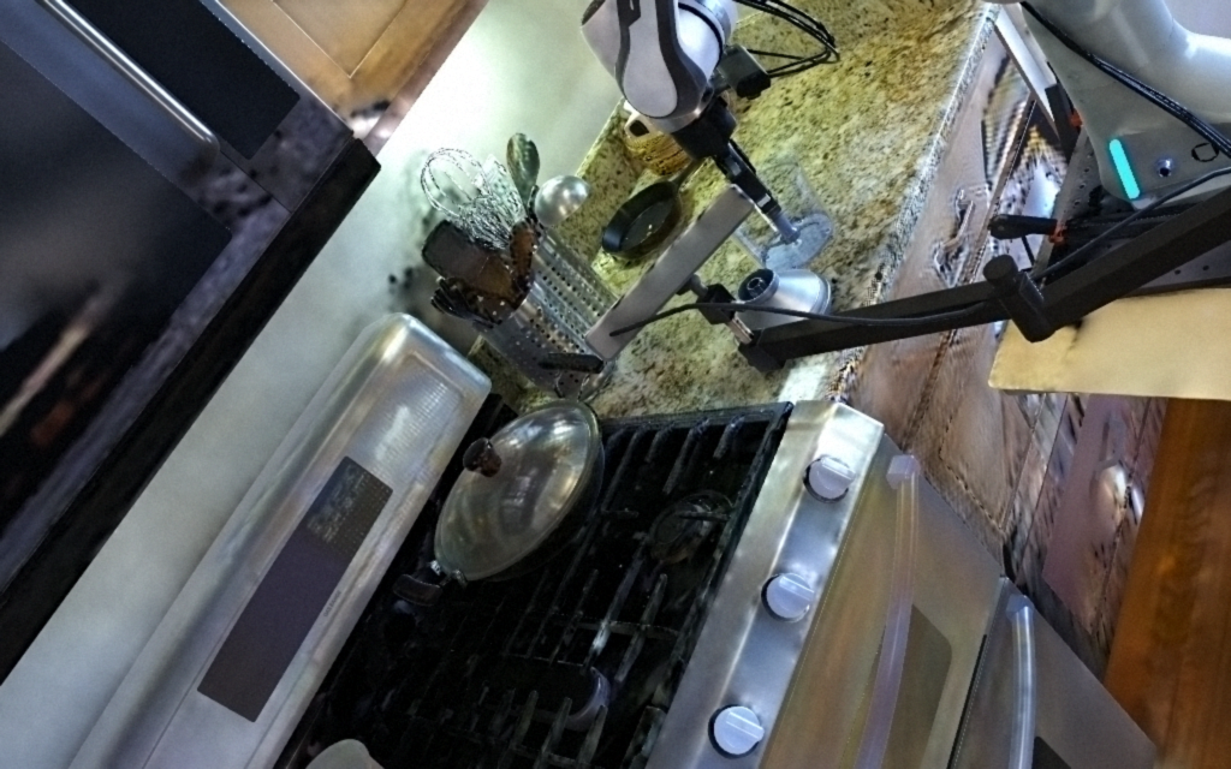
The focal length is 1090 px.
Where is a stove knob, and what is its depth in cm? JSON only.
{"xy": [743, 727], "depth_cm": 100.1}
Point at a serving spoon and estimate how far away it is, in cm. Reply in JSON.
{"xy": [525, 170], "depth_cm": 163.7}
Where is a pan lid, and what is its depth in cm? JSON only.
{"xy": [509, 466], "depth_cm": 133.8}
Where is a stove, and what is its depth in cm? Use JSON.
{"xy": [717, 566], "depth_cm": 115.2}
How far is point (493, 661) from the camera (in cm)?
133.8
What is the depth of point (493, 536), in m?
1.289
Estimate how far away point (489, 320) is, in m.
1.565
